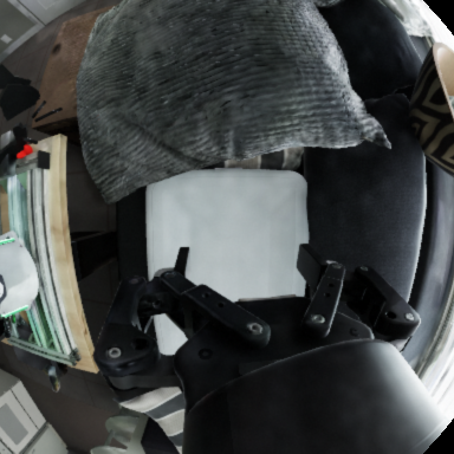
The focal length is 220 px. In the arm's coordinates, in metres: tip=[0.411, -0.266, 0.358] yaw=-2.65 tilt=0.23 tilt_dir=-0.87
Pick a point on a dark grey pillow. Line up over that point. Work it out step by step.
Dark grey pillow: at (267, 80)
Where the gripper would land: (225, 219)
Offset right in the image ≈ 0.050 m
Offset up in the image ≈ 0.199 m
Image right, in the arm's axes = (cos(yaw), sin(yaw)) = (cos(-2.65), sin(-2.65)) = (-0.882, -0.472)
Image up, in the arm's axes = (-sin(yaw), cos(yaw)) = (0.472, -0.882)
Move = offset right · image right + offset up · image up = 0.050 · (-0.882, -0.472) + 0.199 · (0.472, -0.882) = (0.050, -0.199) m
Target = tip + move = (0.411, -0.266) + (0.050, -0.199) = (0.461, -0.465) m
Length of the move = √(0.050² + (-0.199)²) = 0.205 m
Lined up to begin with (within 0.02 m)? 0.205 ≥ 0.02, so no
